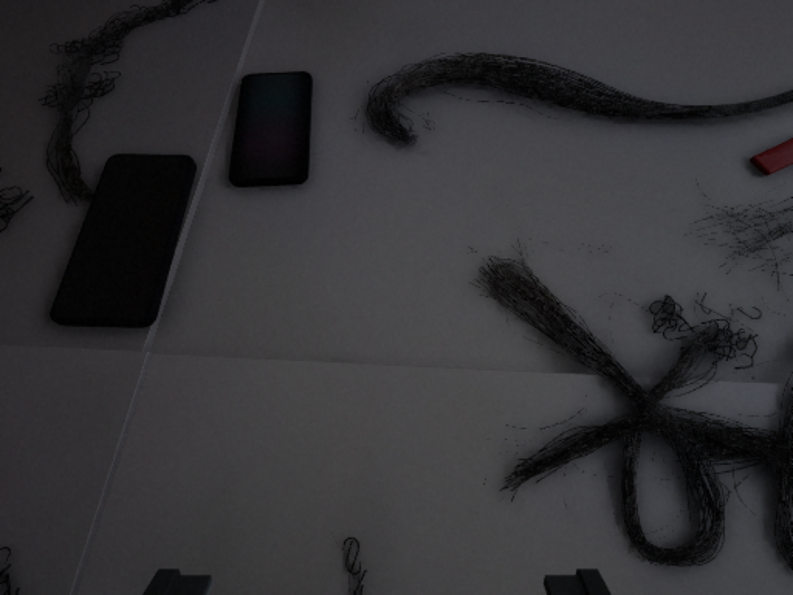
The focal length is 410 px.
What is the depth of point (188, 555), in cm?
25.6
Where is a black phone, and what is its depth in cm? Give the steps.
Position in the image: (126, 250)
Edges: (80, 228), (174, 253)
Apparent size = √((174 − 80)² + (253 − 228)²) = 97 px
Actual size ≈ 8.3 cm
Distance = focal length × actual size ÷ apparent size = 410 × 8.3 ÷ 97 = 35.1 cm
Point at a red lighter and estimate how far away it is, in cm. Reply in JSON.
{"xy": [773, 165], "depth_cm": 36.8}
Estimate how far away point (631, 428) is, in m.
0.270
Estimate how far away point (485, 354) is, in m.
0.314
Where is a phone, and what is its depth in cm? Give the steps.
Position in the image: (288, 98)
Edges: (235, 127), (311, 131)
Apparent size = √((311 − 235)² + (131 − 127)²) = 76 px
Actual size ≈ 7.2 cm
Distance = focal length × actual size ÷ apparent size = 410 × 7.2 ÷ 76 = 38.8 cm
